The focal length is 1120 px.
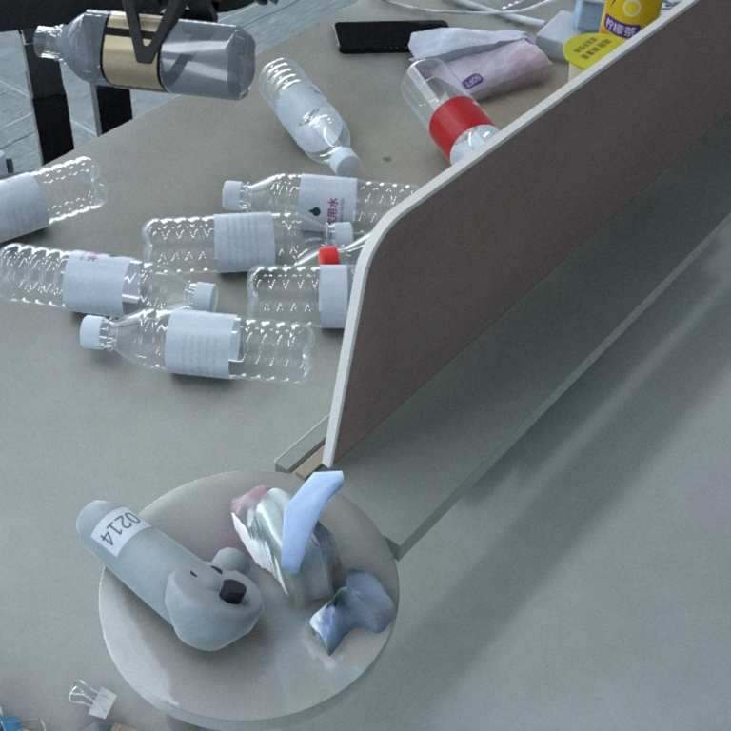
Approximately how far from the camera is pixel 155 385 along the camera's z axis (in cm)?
102.3

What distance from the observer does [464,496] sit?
948 mm

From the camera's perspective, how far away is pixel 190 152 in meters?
1.29

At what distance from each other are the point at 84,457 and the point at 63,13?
0.74m

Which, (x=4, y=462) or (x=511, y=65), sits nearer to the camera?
(x=4, y=462)

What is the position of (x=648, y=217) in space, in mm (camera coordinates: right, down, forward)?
(261, -137, 1030)

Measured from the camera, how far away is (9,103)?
8.936ft

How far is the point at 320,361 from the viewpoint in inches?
41.61

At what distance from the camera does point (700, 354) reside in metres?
1.09

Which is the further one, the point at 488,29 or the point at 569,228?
the point at 488,29

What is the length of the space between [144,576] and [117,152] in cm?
73.1

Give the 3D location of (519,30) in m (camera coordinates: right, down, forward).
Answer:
(0.214, -0.465, 1.552)

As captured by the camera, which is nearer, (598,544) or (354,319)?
(354,319)

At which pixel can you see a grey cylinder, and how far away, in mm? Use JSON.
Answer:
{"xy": [220, 610], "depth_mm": 645}

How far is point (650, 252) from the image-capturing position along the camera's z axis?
0.99 metres

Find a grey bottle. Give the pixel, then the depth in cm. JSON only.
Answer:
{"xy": [101, 42], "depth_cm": 98.9}

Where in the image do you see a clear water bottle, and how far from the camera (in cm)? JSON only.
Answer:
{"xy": [315, 122], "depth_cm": 125.5}

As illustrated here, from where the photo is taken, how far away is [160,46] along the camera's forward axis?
3.220ft

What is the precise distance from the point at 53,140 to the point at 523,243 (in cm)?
105.1

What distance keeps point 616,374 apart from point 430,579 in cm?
30.6
